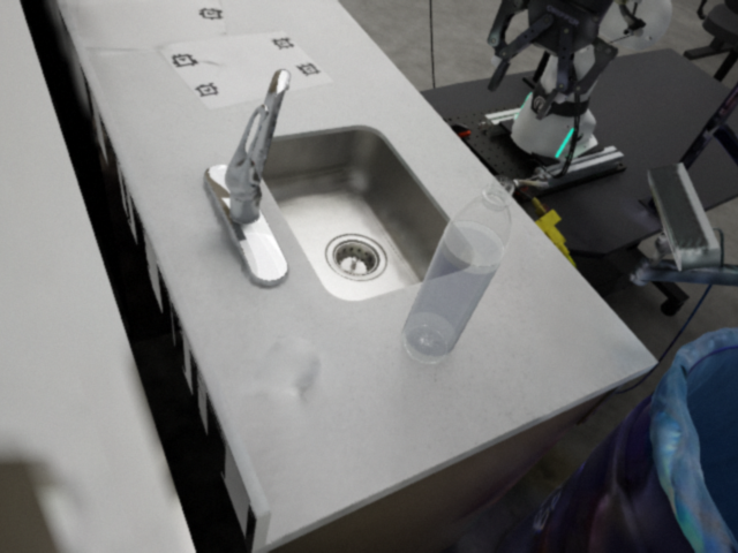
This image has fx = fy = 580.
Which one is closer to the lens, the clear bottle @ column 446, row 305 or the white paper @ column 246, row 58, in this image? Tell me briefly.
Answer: The clear bottle.
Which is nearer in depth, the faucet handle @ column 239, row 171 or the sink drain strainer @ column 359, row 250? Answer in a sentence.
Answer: The nearer one is the faucet handle.
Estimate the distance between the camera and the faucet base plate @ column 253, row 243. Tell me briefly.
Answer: Around 82.8cm.
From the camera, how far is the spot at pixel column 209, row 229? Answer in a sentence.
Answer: Its depth is about 85.1cm.
